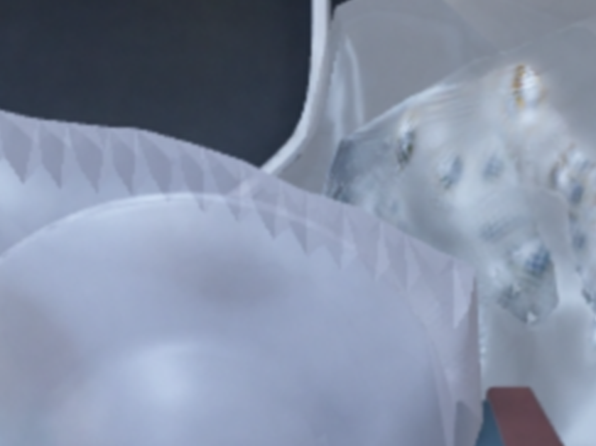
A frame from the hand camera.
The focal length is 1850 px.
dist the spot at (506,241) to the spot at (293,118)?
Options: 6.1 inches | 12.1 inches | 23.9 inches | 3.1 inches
3.1 inches
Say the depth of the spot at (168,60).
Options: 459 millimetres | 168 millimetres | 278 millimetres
459 millimetres
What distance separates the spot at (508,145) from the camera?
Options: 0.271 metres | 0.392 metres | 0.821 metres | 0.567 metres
0.392 metres
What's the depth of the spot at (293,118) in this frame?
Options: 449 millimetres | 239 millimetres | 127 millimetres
449 millimetres
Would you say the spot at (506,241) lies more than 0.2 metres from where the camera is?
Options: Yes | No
Yes
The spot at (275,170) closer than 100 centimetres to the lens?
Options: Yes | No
Yes
